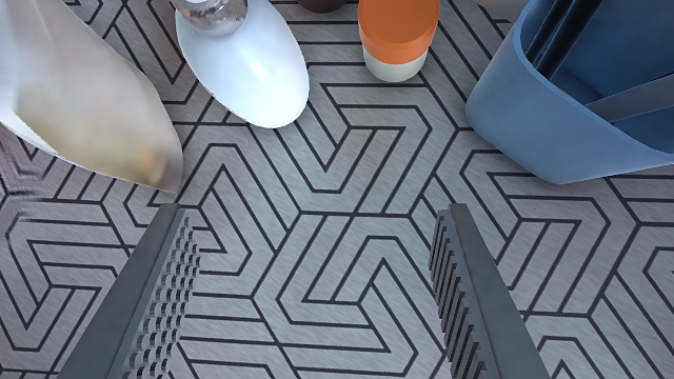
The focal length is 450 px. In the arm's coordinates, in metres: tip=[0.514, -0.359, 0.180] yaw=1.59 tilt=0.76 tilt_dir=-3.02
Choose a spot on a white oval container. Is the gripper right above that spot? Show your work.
White oval container: at (253, 62)
Spot straight below the gripper: (346, 224)
Error right in the image ≈ -0.036 m
Error up in the image ≈ 0.070 m
Image right, in the arm's axes = (cos(yaw), sin(yaw)) = (cos(1.59), sin(1.59)) = (-0.019, 1.000)
Image up, in the arm's axes = (-sin(yaw), cos(yaw)) = (-1.000, -0.019)
Move = error right * image right + error up * image up = -0.036 * (-0.019, 1.000) + 0.070 * (-1.000, -0.019) = (-0.069, -0.037) m
Target = tip + move = (0.514, -0.359) + (-0.069, -0.037) = (0.445, -0.396) m
Distance to move = sqrt((-0.069)^2 + (-0.037)^2) = 0.078 m
Lined up (within 0.02 m)? 0.078 >= 0.02, so no
